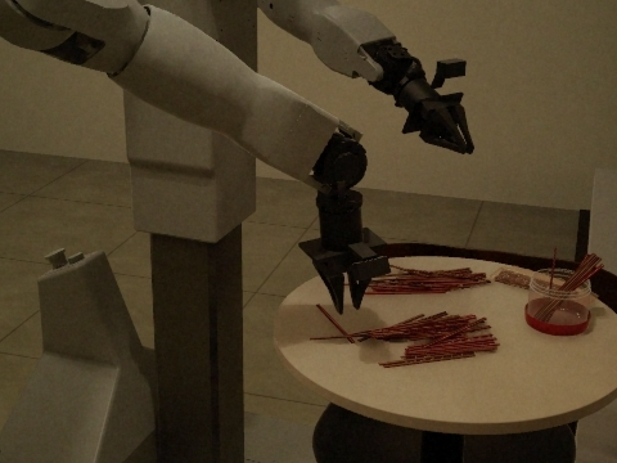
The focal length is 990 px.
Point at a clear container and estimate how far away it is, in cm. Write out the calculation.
Position in the image: (550, 310)
Edges: (527, 302), (589, 302)
Size in pixels = 589 - 527 = 62 px
Real size: about 8.4 cm
Distance = focal length * real size / size in pixels = 990 * 8.4 / 62 = 134.1 cm
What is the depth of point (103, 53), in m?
1.087
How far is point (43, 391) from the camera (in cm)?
178.8
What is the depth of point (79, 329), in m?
1.796
